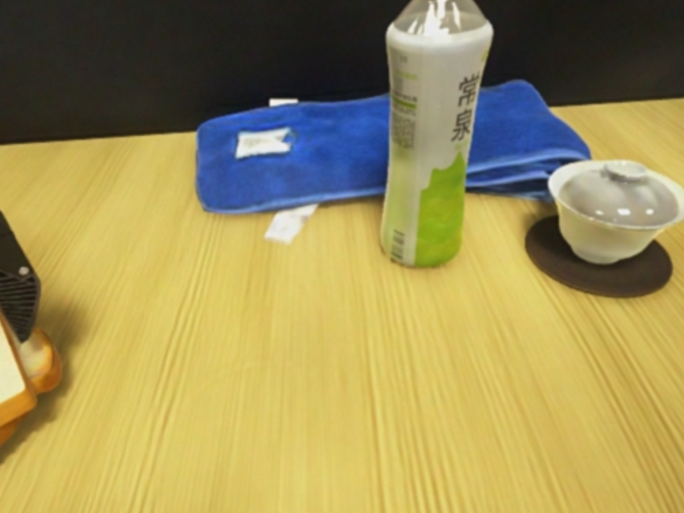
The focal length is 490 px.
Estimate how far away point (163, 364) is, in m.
0.329
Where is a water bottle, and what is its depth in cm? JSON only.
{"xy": [428, 195], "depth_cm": 34.2}
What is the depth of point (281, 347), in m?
0.332
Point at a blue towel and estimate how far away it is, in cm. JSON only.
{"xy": [263, 144], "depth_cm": 48.8}
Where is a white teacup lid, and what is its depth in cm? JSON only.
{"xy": [624, 188], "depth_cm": 32.8}
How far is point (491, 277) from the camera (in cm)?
37.0
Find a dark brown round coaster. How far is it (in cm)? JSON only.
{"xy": [638, 281], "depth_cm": 35.0}
